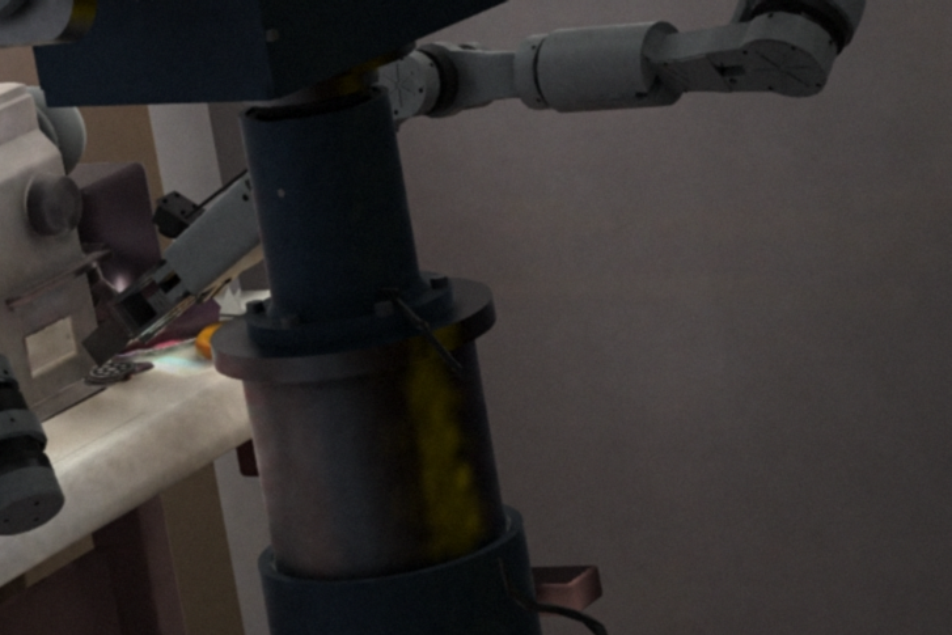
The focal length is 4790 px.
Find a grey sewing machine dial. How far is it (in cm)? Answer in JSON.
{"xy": [64, 204], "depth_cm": 347.0}
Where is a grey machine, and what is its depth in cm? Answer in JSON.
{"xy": [93, 259], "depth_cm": 349.8}
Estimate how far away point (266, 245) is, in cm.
268.2
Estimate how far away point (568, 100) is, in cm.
323.7
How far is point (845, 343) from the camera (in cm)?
437.8
